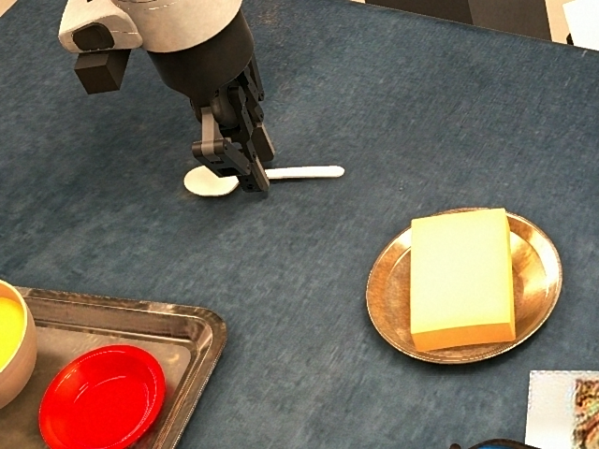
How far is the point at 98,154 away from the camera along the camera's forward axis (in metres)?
1.09

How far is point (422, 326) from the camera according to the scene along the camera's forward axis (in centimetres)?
82.4

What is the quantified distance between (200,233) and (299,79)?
18.1 centimetres

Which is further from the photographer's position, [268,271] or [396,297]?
[268,271]

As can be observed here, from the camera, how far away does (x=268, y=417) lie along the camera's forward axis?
0.85 meters

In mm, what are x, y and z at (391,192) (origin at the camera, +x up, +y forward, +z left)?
(25, 958, -72)

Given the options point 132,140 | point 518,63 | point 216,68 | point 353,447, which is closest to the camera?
point 353,447

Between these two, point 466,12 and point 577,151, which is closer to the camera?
point 577,151

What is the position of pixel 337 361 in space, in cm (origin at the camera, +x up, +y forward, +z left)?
(-9.7, 86.6, -2.7)

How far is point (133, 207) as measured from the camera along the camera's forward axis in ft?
3.38

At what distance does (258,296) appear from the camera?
92.7 centimetres

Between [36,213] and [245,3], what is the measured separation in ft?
0.96

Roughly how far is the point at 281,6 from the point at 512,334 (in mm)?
467

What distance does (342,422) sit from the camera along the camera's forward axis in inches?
32.74

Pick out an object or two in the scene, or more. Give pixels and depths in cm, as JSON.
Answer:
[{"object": "yellow sponge", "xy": [471, 247], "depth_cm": 85.7}, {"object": "red plate", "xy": [126, 398], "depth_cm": 89.2}]

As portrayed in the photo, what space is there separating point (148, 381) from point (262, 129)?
0.23 m

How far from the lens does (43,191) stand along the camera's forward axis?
1.08m

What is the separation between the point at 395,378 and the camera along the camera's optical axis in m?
0.84
